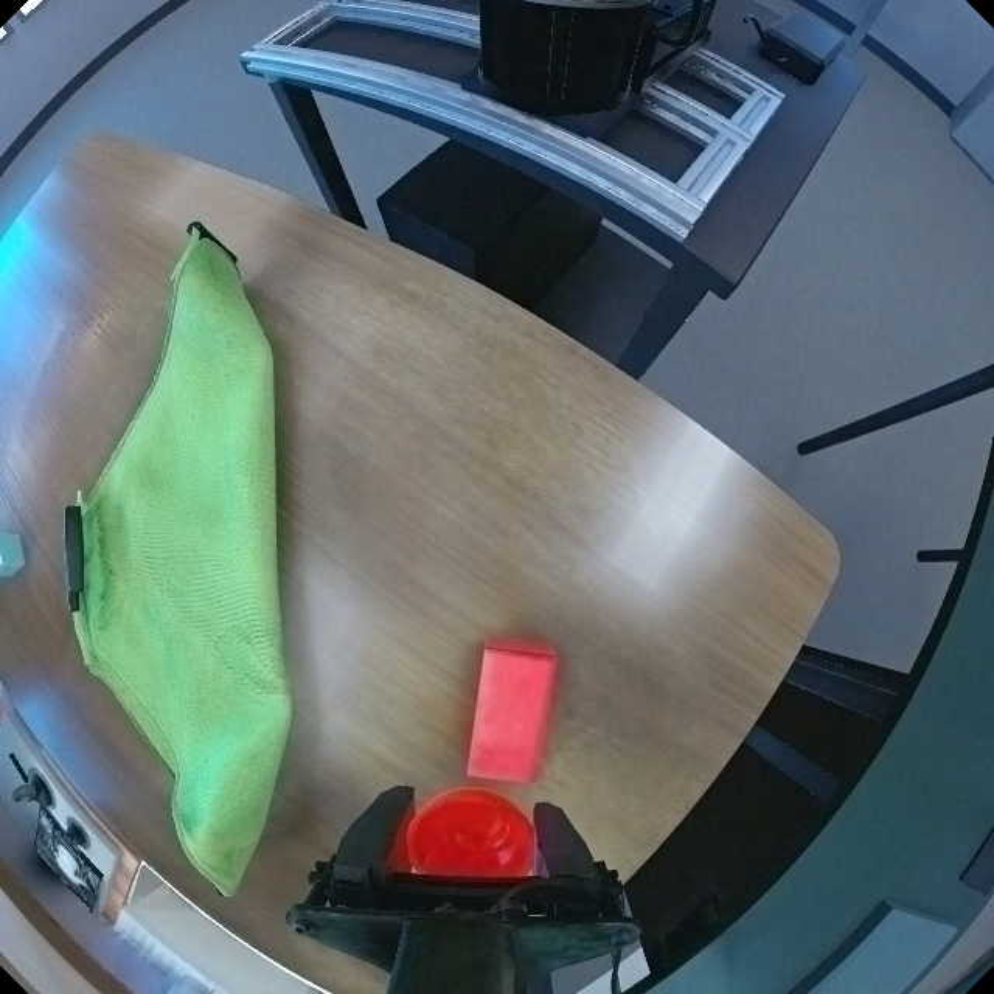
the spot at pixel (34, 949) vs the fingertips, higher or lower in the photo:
lower
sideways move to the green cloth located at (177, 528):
left 0.153 metres
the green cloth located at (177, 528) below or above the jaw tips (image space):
above
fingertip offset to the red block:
right 0.013 metres, up 0.049 metres, forward 0.021 metres
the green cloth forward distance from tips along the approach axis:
0.037 metres
